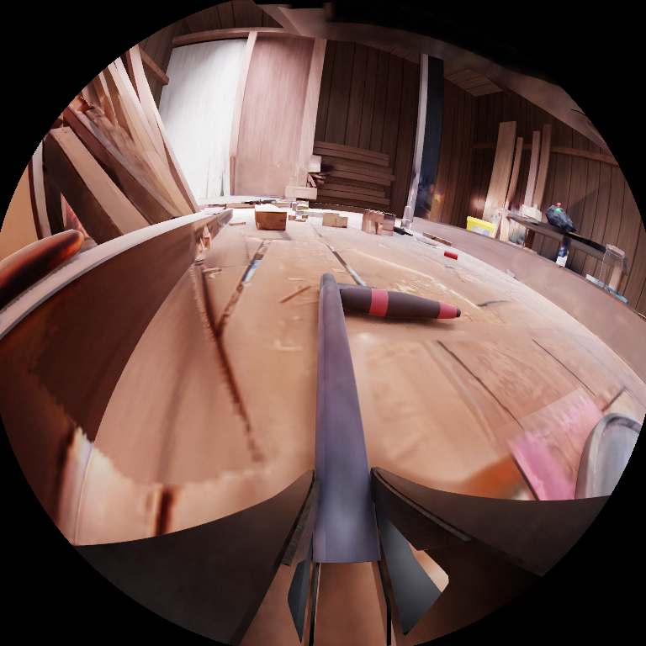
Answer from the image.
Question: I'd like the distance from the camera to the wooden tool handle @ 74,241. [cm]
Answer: 10.9

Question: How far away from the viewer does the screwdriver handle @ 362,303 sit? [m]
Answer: 0.221

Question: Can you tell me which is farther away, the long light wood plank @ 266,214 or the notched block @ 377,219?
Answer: notched block

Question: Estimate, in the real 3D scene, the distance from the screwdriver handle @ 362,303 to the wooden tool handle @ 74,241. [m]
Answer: 0.287

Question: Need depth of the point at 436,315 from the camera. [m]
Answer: 0.225

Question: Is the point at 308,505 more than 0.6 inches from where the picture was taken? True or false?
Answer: true

